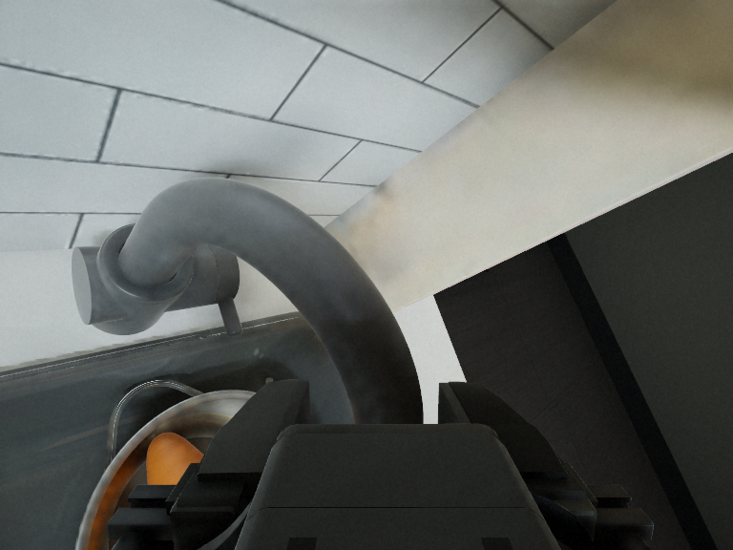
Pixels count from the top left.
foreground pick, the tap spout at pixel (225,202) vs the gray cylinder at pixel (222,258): the tap spout
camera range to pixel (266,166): 0.18 m
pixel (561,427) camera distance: 1.50 m
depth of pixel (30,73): 0.10 m
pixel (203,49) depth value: 0.11 m
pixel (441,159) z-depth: 0.21 m
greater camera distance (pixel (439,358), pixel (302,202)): pixel (439,358)
